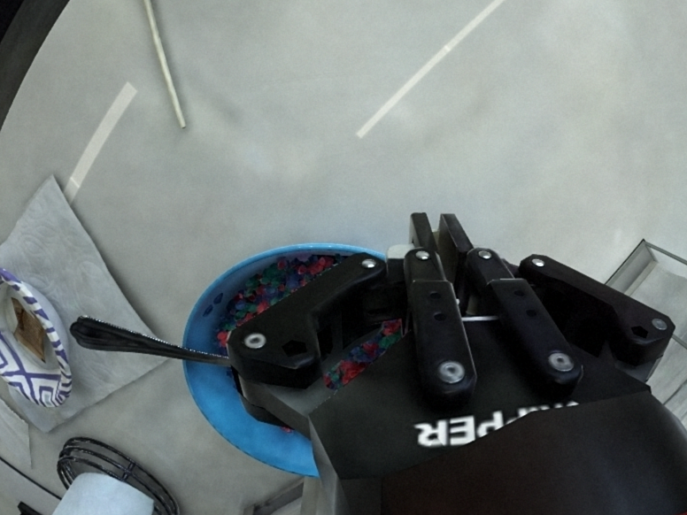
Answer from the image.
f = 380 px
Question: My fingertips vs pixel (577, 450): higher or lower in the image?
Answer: higher

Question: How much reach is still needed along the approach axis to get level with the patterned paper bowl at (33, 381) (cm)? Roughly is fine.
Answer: 2 cm

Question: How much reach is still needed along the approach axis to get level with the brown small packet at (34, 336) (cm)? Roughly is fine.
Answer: 4 cm

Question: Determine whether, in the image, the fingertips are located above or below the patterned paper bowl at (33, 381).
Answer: above

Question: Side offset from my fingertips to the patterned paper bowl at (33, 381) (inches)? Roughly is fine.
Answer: 15 in left

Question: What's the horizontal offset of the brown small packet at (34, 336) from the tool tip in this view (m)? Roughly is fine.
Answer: 0.35 m left

